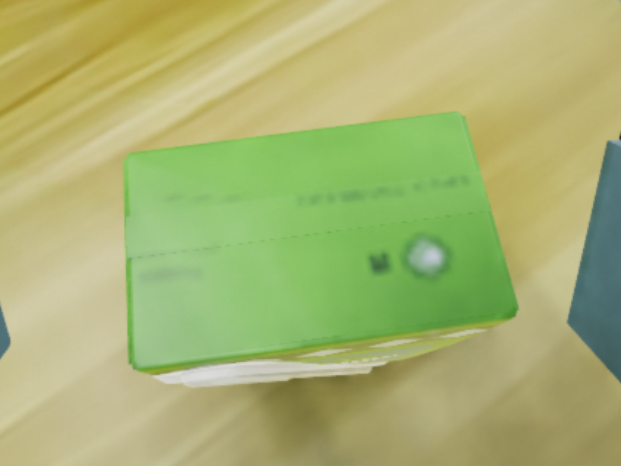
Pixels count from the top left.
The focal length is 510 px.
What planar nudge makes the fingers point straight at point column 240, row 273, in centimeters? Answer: left 0.7 cm; down 1.0 cm
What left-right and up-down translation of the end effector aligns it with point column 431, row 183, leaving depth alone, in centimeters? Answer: right 2.6 cm; up 0.2 cm
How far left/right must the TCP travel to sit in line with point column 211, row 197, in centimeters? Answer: left 1.3 cm
